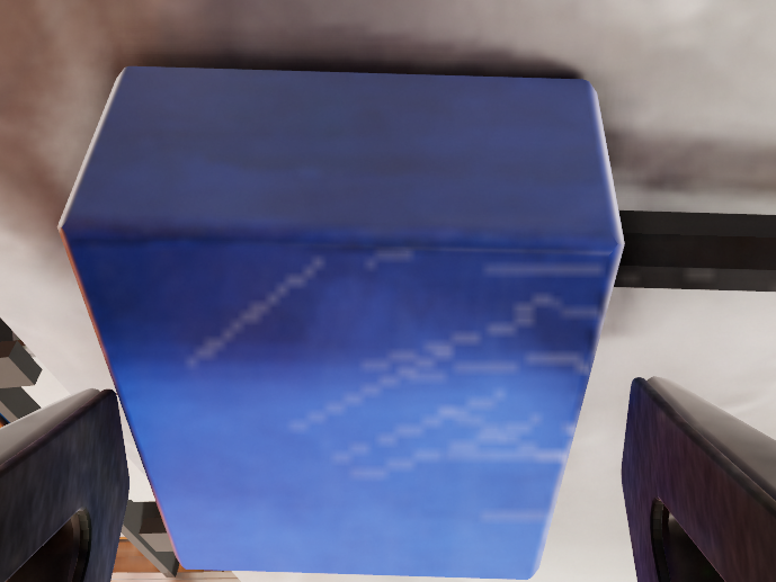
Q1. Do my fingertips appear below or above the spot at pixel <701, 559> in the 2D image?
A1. The fingertips appear above the spot at pixel <701, 559> in the 2D image.

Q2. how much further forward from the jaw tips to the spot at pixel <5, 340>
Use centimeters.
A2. That'd be 5.7 centimeters.

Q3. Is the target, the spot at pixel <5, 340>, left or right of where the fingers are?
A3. It's left for the spot at pixel <5, 340>.

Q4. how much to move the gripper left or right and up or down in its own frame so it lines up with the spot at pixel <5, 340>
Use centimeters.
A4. It's 6.7 centimeters left and 2.4 centimeters down.

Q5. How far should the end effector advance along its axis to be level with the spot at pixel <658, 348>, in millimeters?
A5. 12 millimeters or so.

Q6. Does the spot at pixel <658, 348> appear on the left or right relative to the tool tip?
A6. Hmm, right.

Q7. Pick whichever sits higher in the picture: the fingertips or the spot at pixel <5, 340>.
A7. In the picture, the spot at pixel <5, 340> appears higher than the fingertips.

